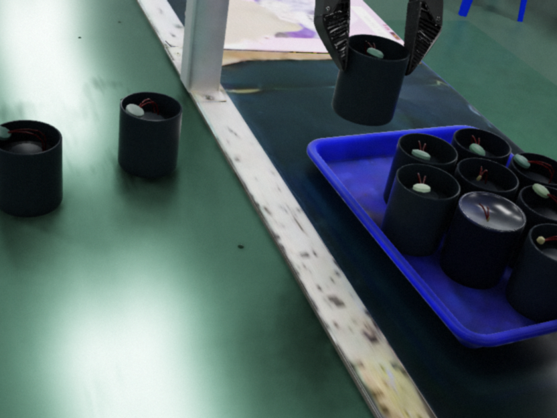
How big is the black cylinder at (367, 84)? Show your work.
Real span ~ 9.2 cm
Endpoints: (357, 123), (381, 36)
Span in pixels = sqrt((381 - 357)**2 + (123 - 36)**2) = 90 px
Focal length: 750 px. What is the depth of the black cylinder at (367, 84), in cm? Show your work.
Depth = focal length * real span / span in pixels = 750 * 9.2 / 90 = 76.7 cm
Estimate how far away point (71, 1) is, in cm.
113.0
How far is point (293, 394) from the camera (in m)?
0.572
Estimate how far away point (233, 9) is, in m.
1.190
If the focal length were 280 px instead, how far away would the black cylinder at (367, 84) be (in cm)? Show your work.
Depth = focal length * real span / span in pixels = 280 * 9.2 / 90 = 28.6 cm
